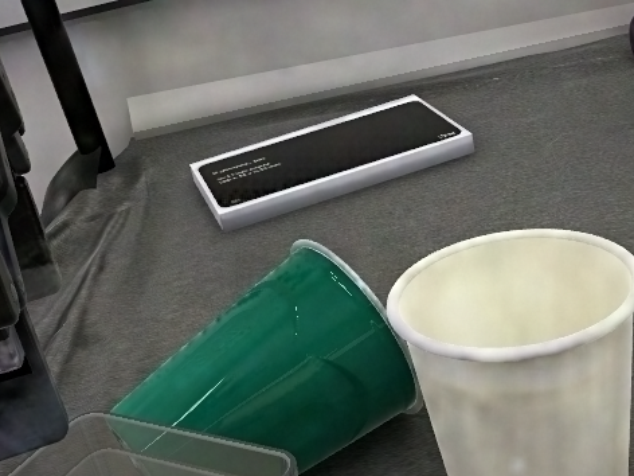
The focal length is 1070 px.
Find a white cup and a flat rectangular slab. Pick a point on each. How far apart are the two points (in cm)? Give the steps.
White cup: at (520, 339), depth ≈ 42.5 cm
Flat rectangular slab: at (286, 159), depth ≈ 81.5 cm
Difference in the image plane ≈ 16.5 cm
Depth difference = 81.5 - 42.5 = 39.0 cm
Distance = √(difference in the image plane² + depth difference²) = √(16.5² + 39.0²) = 42.3 cm
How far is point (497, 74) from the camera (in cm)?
92.9
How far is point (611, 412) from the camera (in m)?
0.366
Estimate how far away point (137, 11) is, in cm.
95.5
